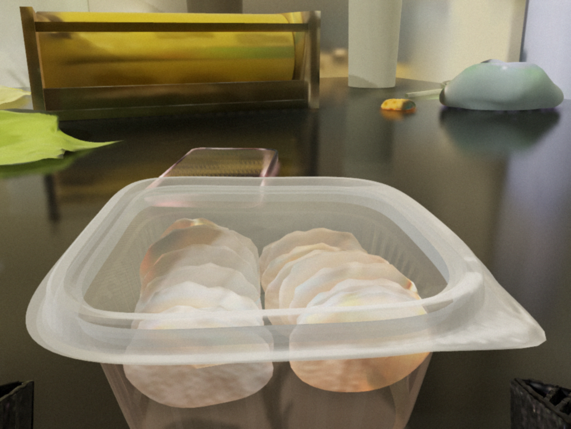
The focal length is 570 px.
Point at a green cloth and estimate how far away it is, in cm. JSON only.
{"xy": [43, 130], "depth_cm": 58.1}
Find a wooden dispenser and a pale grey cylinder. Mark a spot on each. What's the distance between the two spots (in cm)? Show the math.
Wooden dispenser: at (165, 96), depth ≈ 79.8 cm
Pale grey cylinder: at (381, 51), depth ≈ 115.9 cm
Difference across the image ≈ 40.3 cm
Depth difference = 115.9 - 79.8 = 36.1 cm
Distance = √(difference across the image² + depth difference²) = √(40.3² + 36.1²) = 54.1 cm
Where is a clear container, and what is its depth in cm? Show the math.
Location: (359, 287)
Edge pixels: (29, 302), (517, 302)
Size in pixels = 517 - 29 = 488 px
Physical size ≈ 12.6 cm
Distance = focal length · physical size / size in pixels = 570 · 12.6 / 488 = 14.7 cm
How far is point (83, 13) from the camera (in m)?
0.799
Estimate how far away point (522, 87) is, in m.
0.807
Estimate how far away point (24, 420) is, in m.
0.122
